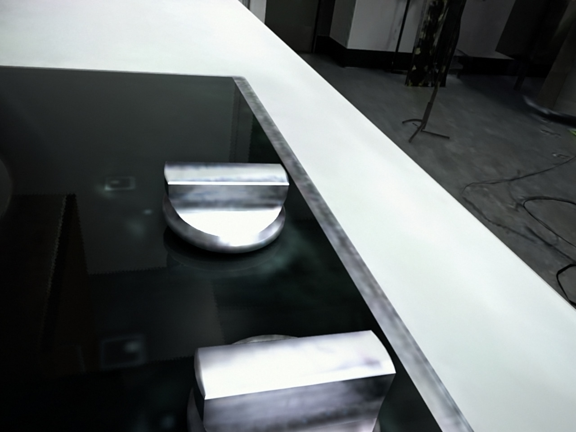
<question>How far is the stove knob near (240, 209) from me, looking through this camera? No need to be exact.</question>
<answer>About 15 centimetres</answer>
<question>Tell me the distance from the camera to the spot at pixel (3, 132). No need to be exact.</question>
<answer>About 19 centimetres</answer>
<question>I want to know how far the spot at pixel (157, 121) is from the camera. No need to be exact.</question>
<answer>About 22 centimetres</answer>
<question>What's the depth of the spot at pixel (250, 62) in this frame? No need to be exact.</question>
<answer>About 35 centimetres</answer>
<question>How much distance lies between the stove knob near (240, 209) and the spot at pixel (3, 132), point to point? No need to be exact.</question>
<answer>About 12 centimetres</answer>
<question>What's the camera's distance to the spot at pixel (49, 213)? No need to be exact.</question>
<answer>About 15 centimetres</answer>
